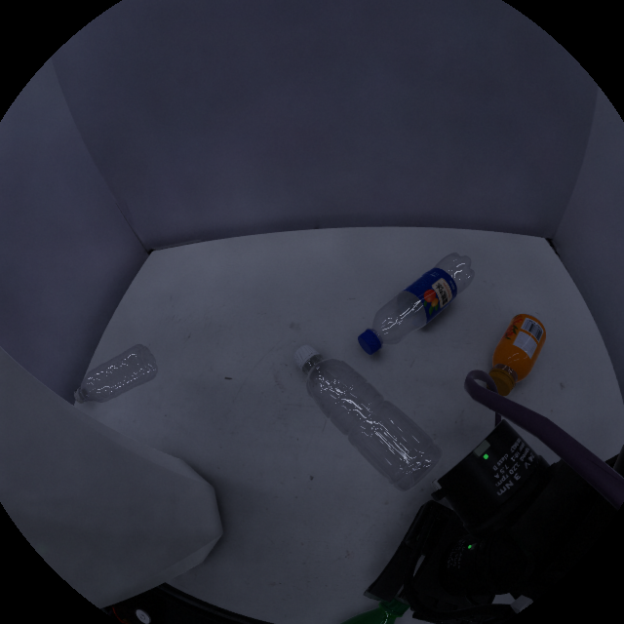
Question: Checking: how far is the clear plastic bottle located at (x=387, y=423) from my camera right now?
a. 14.5 centimetres
b. 6.2 centimetres
c. 22.2 centimetres
d. 9.5 centimetres
Answer: c. 22.2 centimetres

Question: Distance, the clear plastic bottle located at (x=387, y=423) to the orange plastic bottle located at (x=514, y=362)?
a. 11.2 centimetres
b. 18.5 centimetres
Answer: b. 18.5 centimetres

Question: Camera distance of the orange plastic bottle located at (x=514, y=362)?
a. 33.5 centimetres
b. 23.8 centimetres
Answer: b. 23.8 centimetres

Question: How far off is the spot at pixel (x=214, y=210) from the spot at pixel (x=210, y=378)?
a. 63.5 centimetres
b. 40.4 centimetres
c. 16.3 centimetres
d. 25.7 centimetres
Answer: b. 40.4 centimetres

